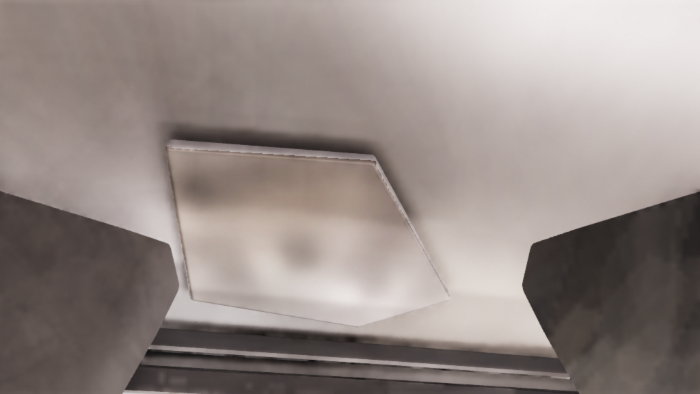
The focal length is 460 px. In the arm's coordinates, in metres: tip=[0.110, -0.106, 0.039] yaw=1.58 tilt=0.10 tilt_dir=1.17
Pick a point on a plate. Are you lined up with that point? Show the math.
Plate: pixel (317, 228)
Going straight down, the gripper lands at: (344, 220)
Offset right in the image ~ -0.007 m
Offset up in the image ~ -0.002 m
Image right, in the arm's axes = (cos(yaw), sin(yaw)) = (cos(1.58), sin(1.58)) = (-0.009, 1.000)
Image up, in the arm's axes = (-sin(yaw), cos(yaw)) = (-1.000, -0.009)
Move = offset right * image right + offset up * image up = -0.007 * (-0.009, 1.000) + (-0.002) * (-1.000, -0.009) = (0.002, -0.007) m
New position = tip + move = (0.110, -0.106) + (0.002, -0.007) = (0.112, -0.113) m
Length of the move = sqrt(0.002**2 + (-0.007)**2) = 0.007 m
Lined up (within 0.02 m)? 0.007 < 0.02, so yes
